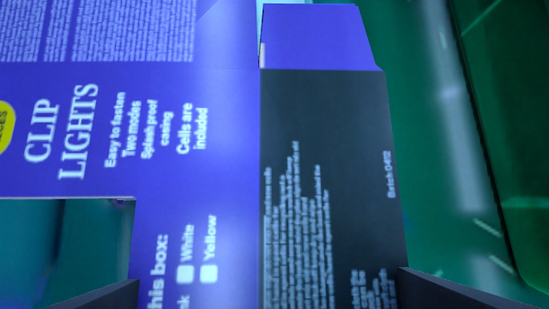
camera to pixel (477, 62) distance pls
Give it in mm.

From where the picture was taken, pixel (477, 62) is about 193 millimeters away.

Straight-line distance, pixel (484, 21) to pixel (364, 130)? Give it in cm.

The segment joining pixel (484, 21) and pixel (364, 130) has a length of 17.7 centimeters.

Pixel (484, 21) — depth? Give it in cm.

The distance from the camera to pixel (484, 21) is 18.3 centimeters.

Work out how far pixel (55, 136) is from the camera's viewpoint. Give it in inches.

The distance between the lens and pixel (55, 136) is 3.1 inches.

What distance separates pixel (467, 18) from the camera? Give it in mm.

The camera sees pixel (467, 18) at a depth of 197 millimeters.

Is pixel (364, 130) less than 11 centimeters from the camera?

Yes.

